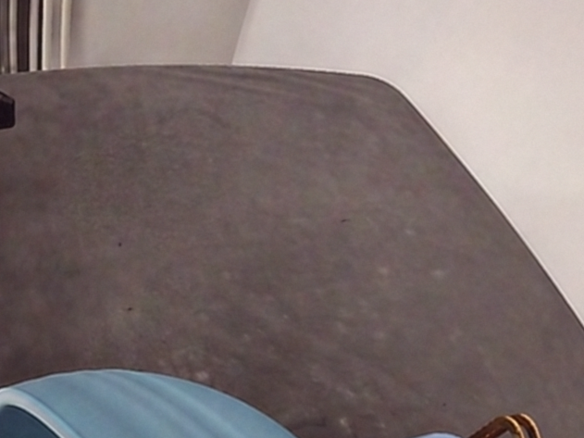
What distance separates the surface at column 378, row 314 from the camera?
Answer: Depth: 46.0 centimetres.
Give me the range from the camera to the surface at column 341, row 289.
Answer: Estimated at 46.9 centimetres.
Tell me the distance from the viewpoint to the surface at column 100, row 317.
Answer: Estimated at 37.3 centimetres.
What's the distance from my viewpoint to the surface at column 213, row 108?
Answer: Its depth is about 63.5 centimetres.
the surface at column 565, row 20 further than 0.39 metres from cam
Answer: Yes.
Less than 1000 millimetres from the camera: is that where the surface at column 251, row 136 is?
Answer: Yes.
